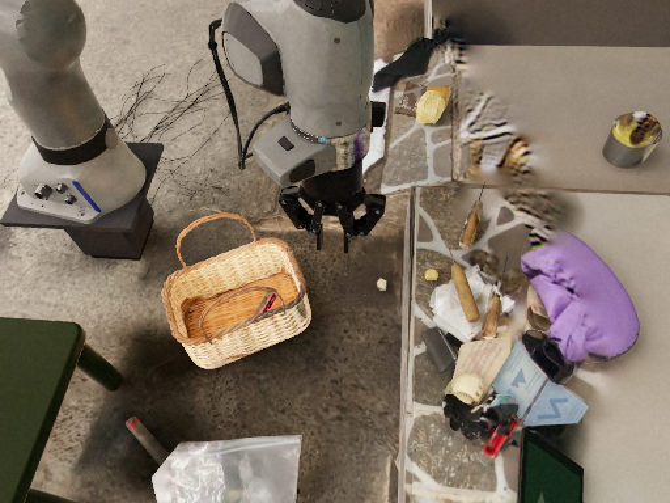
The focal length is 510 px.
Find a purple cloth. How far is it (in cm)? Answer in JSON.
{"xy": [580, 292], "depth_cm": 72.9}
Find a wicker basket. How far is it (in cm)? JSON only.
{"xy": [236, 283], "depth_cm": 98.8}
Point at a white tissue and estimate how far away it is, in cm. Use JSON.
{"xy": [459, 322], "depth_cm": 75.9}
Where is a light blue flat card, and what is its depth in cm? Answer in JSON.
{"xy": [565, 410], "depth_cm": 68.7}
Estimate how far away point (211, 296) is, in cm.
98.8
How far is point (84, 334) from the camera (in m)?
0.77
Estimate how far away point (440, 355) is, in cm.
73.1
